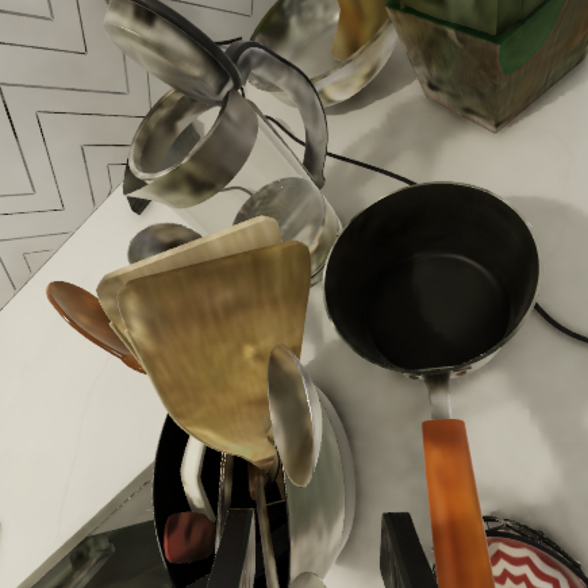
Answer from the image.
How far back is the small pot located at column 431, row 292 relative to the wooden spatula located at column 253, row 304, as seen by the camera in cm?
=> 20.6 centimeters.
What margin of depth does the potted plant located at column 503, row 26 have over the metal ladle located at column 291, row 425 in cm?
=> 11.5 centimeters.
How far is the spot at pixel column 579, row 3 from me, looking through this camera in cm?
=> 30.6 centimeters.
